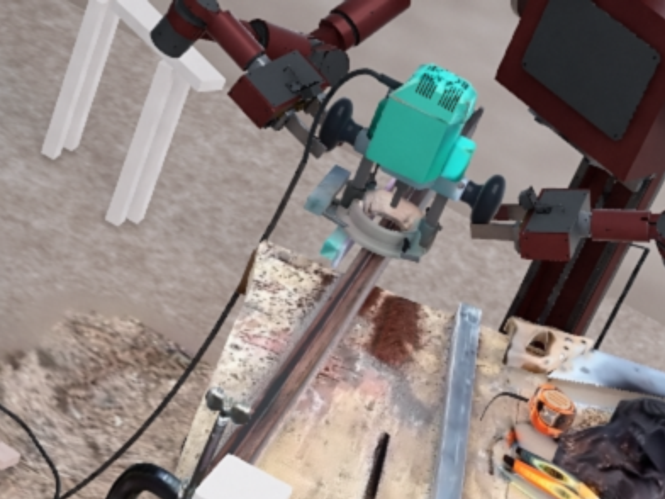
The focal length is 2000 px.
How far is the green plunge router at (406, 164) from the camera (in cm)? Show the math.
Real span ≈ 26.7 cm
Edge pixels: (307, 198), (474, 142)
Apparent span = √((474 - 307)² + (198 - 142)²) = 176 px
Depth = focal length × real span / apparent span = 2000 × 26.7 / 176 = 303.4 cm
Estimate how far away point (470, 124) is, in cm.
343.9
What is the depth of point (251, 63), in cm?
300.5
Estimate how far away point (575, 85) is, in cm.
323.5
